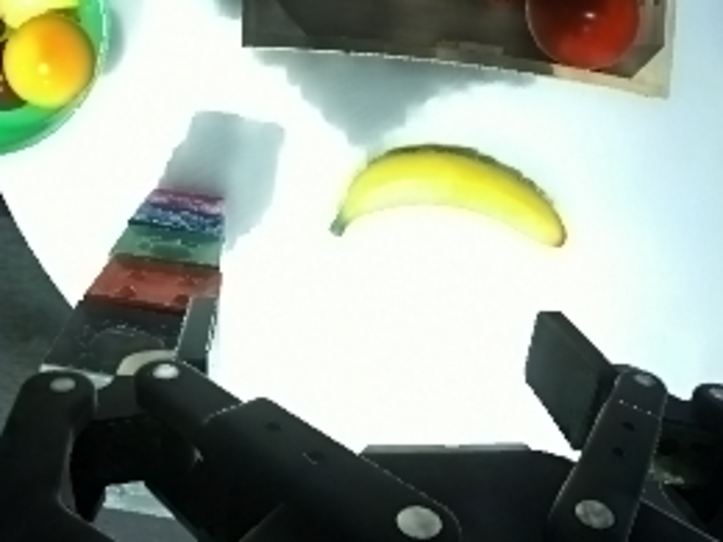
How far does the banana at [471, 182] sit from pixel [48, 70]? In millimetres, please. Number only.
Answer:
274
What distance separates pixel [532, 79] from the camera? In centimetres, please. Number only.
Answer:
43.4
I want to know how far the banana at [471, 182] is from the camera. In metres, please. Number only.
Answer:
0.412
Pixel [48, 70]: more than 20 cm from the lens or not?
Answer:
yep
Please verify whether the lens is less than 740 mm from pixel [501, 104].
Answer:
yep
